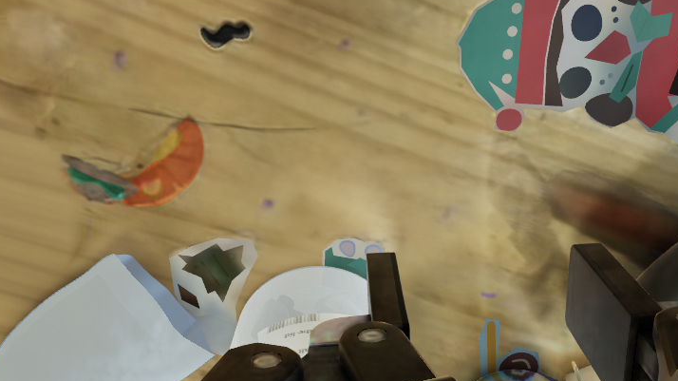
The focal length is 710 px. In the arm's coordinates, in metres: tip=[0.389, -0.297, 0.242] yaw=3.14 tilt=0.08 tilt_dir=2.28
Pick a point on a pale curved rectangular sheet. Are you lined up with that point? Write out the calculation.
Pale curved rectangular sheet: pixel (65, 359)
Going straight down, the gripper lands at: (389, 100)
Offset right in the image ≈ -0.169 m
Offset up in the image ≈ -0.116 m
Image right, in the arm's axes = (cos(yaw), sin(yaw)) = (cos(3.14), sin(3.14)) = (-1.000, 0.002)
Image up, in the arm's axes = (-sin(yaw), cos(yaw)) = (-0.002, -1.000)
Move = offset right * image right + offset up * image up = -0.169 * (-1.000, 0.002) + (-0.116) * (-0.002, -1.000) = (0.169, 0.116) m
Goal = tip + move = (0.389, -0.297) + (0.169, 0.116) = (0.558, -0.181) m
Distance to move = sqrt(0.169^2 + 0.116^2) = 0.205 m
Lined up (within 0.02 m)? 0.205 >= 0.02, so no
